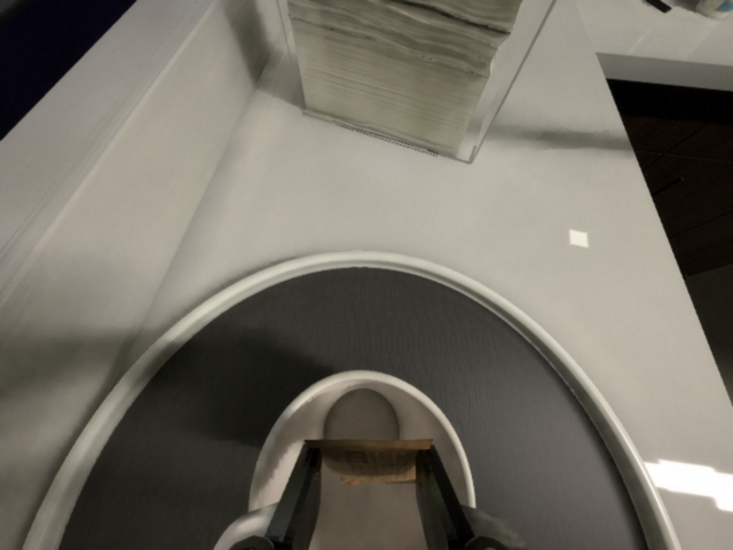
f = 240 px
From point [480, 203] to the clear napkin holder at [495, 38] it is 6.2in.
The camera is separated from the clear napkin holder at [495, 38] by 8.6in.
The z-distance from the camera to point [480, 203] is 12.3in.
Between point [9, 476] and point [631, 93], the more distant from the lens is point [631, 93].
The extra depth of point [292, 214] over point [402, 523] is 6.8in.
